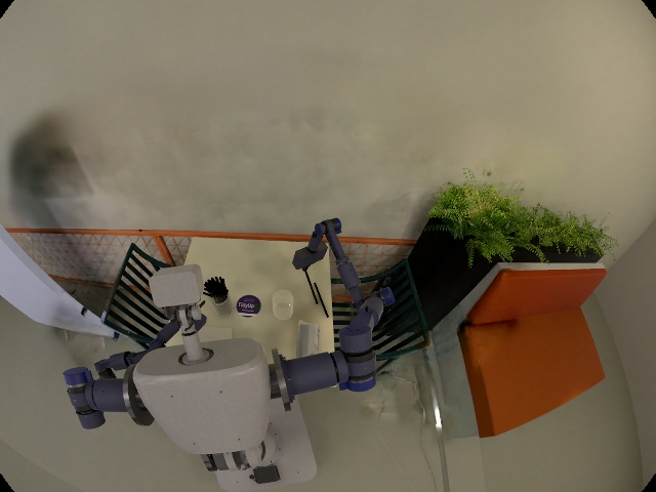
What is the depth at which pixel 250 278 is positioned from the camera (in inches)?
53.27

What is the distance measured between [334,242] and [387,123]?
0.552 m

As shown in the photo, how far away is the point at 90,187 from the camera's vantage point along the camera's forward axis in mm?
1143

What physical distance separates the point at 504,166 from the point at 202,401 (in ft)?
5.325

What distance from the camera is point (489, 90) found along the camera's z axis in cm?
91.2

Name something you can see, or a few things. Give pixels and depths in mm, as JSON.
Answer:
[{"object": "chair", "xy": [139, 339], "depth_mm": 1136}, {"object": "clear jar", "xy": [280, 299], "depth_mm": 1157}]

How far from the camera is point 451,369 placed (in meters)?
1.690

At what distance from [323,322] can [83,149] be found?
5.039 ft

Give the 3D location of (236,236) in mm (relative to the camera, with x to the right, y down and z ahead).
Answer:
(-527, -56, 1519)

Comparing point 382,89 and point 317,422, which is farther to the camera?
point 317,422

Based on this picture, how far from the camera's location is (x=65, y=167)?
3.292 feet

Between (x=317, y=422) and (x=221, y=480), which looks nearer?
(x=221, y=480)

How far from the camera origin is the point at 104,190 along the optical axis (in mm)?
1177

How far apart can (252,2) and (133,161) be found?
3.028 feet

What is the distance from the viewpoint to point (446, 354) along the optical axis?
1.789 meters

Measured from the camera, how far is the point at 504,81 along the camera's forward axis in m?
0.866

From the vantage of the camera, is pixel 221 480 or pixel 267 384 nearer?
pixel 267 384

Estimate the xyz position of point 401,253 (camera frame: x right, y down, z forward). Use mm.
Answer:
(485, 51, 1776)
